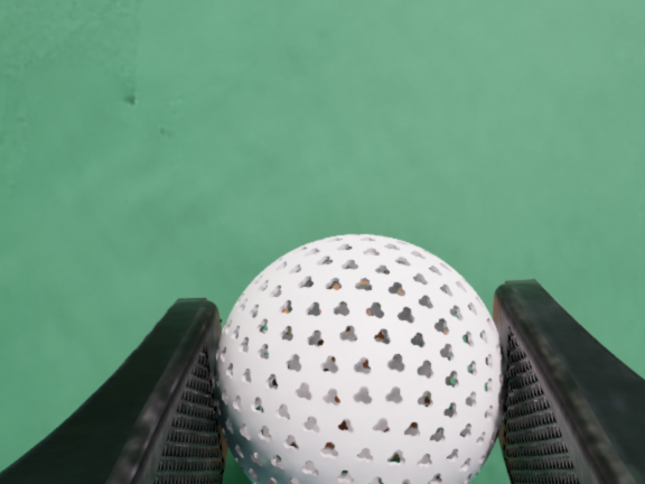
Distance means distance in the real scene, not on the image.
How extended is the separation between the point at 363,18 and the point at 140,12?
5.4 centimetres

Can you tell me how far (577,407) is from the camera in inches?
3.40

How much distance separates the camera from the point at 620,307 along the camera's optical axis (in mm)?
194

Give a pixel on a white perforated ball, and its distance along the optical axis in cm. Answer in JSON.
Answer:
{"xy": [241, 359], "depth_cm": 10.4}

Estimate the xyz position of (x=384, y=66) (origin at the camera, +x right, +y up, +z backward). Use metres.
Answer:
(0.015, 0.042, -0.199)

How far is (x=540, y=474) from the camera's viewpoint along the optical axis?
10.0 cm

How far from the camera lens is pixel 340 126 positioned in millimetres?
198

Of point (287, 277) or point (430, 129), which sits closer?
point (287, 277)

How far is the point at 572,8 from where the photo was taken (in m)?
0.197

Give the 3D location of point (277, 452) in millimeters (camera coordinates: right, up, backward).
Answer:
(-5, -25, -101)

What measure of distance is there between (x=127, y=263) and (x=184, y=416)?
0.343 ft

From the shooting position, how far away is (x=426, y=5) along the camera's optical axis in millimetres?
199

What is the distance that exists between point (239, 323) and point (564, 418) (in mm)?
42

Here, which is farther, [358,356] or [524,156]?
[524,156]

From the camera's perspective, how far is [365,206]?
197mm

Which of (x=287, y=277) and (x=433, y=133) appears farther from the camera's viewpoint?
(x=433, y=133)

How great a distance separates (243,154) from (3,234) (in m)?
0.061

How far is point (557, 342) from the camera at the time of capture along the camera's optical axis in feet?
0.325
